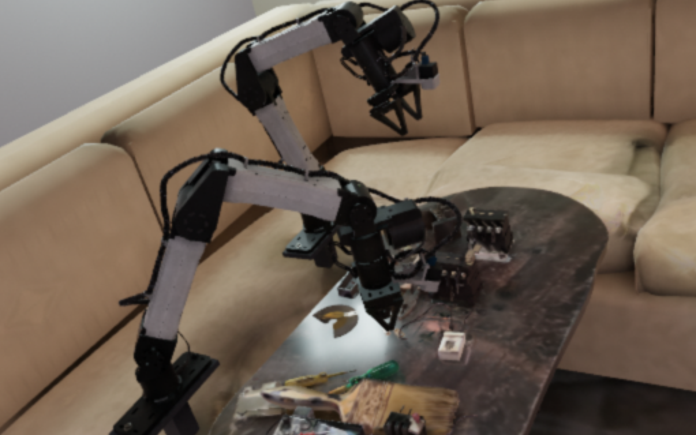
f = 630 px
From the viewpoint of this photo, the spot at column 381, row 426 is 0.94 m away.
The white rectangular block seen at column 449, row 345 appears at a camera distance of 1.08 m.
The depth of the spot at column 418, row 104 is 1.33 m.
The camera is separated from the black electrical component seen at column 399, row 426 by 0.87 m.
